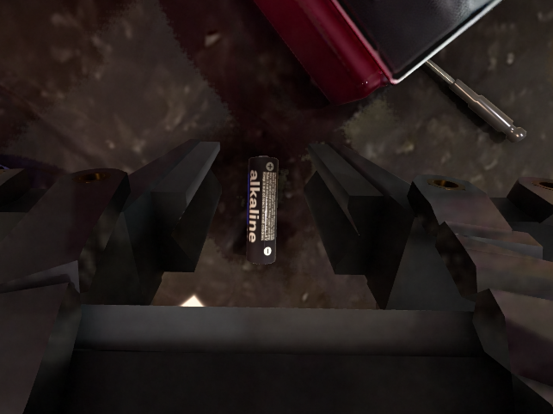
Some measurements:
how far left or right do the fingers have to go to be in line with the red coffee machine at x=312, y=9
Close to 17mm to the right.

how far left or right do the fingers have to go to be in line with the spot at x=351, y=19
Close to 30mm to the right.

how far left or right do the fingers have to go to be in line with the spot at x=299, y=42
Close to 15mm to the right.

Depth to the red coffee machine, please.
About 93mm.

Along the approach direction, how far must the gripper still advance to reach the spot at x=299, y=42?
Something like 24mm.

